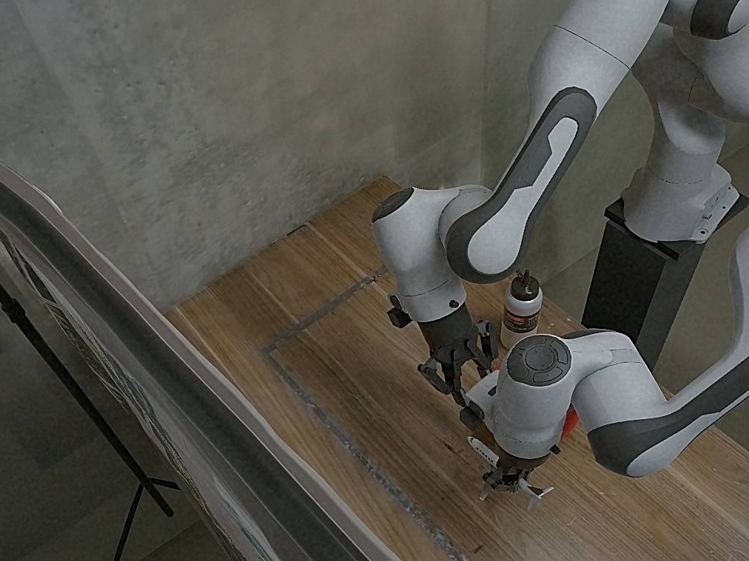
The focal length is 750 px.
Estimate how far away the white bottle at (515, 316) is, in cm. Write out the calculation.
Real size: about 6.1 cm
Opposite edges: (502, 315), (538, 320)
Size in the image = sqrt((538 - 502)^2 + (320 - 315)^2) = 36 px
Depth = focal length * real size / size in the image = 750 * 6.1 / 36 = 127.1 cm
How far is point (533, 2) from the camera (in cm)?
161.0
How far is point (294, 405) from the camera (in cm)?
138.7
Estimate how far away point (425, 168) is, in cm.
176.2
